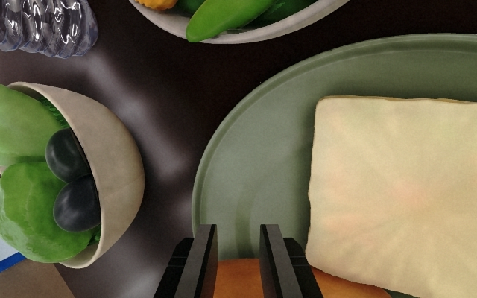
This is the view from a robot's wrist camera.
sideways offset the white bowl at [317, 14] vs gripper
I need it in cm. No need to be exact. 3 centimetres to the right
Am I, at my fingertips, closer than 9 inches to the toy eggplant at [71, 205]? yes
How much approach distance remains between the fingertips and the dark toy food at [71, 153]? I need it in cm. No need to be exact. roughly 7 centimetres
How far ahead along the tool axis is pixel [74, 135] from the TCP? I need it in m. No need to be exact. roughly 0.09 metres
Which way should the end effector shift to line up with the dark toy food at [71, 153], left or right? left
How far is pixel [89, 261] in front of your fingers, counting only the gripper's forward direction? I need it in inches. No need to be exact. roughly 4 inches
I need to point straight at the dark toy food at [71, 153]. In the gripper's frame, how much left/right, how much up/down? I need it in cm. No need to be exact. 11 centimetres to the left; 2 centimetres up
